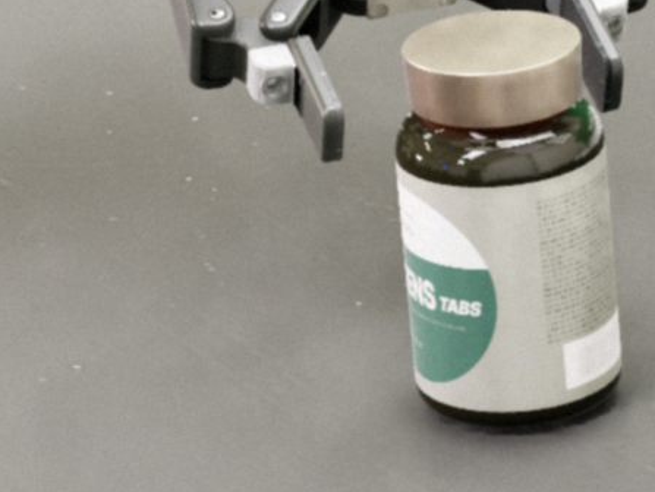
Could you estimate how far the spot at (364,97) is from the camera? No need to be exact.
About 6 feet.
Checking: how far is the supplement bottle at (548,300) from my camera right now? No need to be exact.
About 5 feet.
Can you estimate how far the spot at (535,66) is from the spot at (364,97)? No need to be exact.
About 1 foot.
